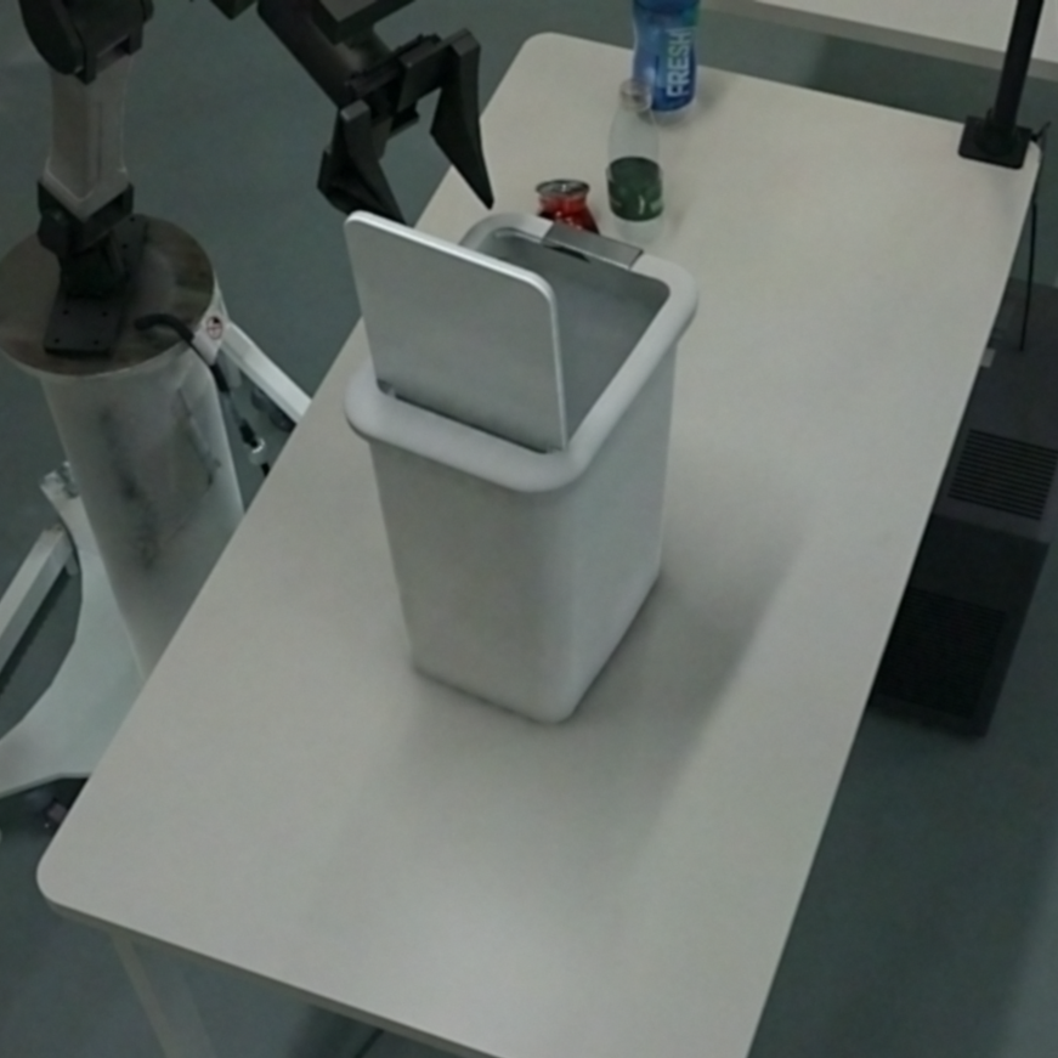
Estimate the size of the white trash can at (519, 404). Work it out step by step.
Physical size ≈ 40.9 cm
Edge pixels: (517, 711), (521, 212)
Size in pixels = √((521 − 517)² + (711 − 212)²) = 499 px
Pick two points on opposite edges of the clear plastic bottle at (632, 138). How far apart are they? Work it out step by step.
Physical size ≈ 17.5 cm
Edge pixels: (629, 79), (638, 245)
Size in pixels = √((638 − 629)² + (245 − 79)²) = 166 px
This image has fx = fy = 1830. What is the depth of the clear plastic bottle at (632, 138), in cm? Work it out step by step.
Distance from the camera = focal length × physical size ÷ size in pixels = 1830 × 17.5 ÷ 166 = 192.9 cm
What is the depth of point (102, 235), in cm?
178.0
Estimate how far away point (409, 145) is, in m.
3.144
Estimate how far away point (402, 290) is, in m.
1.238
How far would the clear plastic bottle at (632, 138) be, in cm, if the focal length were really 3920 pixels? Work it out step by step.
Distance from the camera = focal length × physical size ÷ size in pixels = 3920 × 17.5 ÷ 166 = 413.3 cm
